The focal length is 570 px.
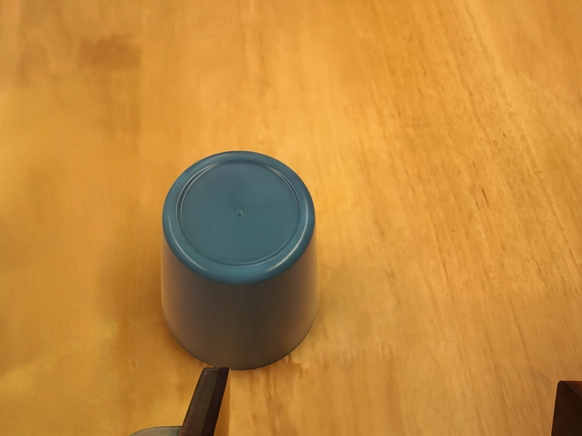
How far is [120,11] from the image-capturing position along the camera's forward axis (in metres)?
0.371

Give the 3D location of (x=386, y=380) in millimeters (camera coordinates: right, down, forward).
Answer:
(45, 76, 267)

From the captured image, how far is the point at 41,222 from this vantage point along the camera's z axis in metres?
0.295

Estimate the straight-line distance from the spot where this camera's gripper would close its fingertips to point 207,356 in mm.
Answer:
113

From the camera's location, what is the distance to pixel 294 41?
369 mm

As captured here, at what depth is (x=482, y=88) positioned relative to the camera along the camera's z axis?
360 mm

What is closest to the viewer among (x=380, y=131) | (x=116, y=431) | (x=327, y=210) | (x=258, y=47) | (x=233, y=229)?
(x=233, y=229)

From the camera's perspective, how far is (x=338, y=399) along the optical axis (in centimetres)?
26.2

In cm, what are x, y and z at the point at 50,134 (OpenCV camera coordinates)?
(-13.5, -4.7, 32.1)

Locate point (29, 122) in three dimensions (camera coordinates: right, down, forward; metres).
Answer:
(-0.149, -0.054, 0.324)

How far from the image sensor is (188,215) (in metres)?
0.209

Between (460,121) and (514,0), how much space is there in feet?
0.403

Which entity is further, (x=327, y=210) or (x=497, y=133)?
(x=497, y=133)

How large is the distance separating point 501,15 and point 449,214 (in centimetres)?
17.0

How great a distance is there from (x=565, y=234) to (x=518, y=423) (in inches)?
4.30

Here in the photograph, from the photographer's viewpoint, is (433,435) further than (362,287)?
No

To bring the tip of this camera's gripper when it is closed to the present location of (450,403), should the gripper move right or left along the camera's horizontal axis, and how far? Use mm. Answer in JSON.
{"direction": "right", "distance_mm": 47}

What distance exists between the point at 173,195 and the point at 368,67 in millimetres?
197

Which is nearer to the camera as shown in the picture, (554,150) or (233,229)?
(233,229)

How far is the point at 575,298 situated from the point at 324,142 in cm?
15.8

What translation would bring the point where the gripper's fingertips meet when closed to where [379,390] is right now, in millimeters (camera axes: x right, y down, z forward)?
(14, 31, 101)

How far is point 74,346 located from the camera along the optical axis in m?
0.265

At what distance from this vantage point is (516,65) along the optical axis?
372 millimetres

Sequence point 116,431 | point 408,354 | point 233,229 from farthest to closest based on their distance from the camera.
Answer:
point 408,354, point 116,431, point 233,229

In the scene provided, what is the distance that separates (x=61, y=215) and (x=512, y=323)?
237mm

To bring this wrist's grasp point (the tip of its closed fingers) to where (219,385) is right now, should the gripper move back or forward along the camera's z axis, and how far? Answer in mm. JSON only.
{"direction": "back", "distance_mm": 27}

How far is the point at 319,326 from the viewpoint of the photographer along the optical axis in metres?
0.278
